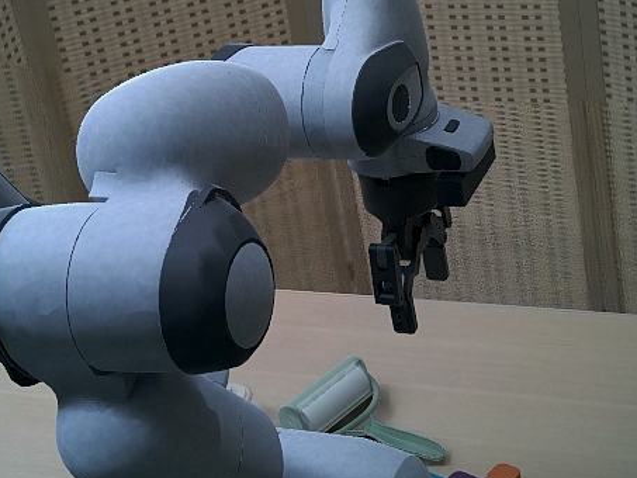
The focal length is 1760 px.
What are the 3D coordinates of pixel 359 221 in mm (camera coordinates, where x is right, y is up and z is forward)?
(74, 32, 3206)

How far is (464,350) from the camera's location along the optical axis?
2.127m

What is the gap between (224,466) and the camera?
1191mm

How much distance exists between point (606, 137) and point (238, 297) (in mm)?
1898

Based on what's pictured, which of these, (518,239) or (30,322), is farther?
(518,239)

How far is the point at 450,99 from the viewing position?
2987 millimetres

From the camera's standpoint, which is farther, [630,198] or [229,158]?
[630,198]

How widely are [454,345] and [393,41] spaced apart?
28.82 inches

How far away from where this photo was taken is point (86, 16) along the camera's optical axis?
2908 mm

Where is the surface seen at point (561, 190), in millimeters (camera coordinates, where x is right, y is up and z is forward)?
(414, 83, 3003)

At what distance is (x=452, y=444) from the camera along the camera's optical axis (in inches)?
77.84

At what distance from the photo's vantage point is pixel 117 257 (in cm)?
109.1

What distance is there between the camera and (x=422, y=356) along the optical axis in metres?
2.132

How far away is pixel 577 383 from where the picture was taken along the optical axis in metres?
2.034

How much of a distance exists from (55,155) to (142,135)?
1.873 metres

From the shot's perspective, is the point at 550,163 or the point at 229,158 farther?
the point at 550,163

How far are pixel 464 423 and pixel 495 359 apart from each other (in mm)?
125
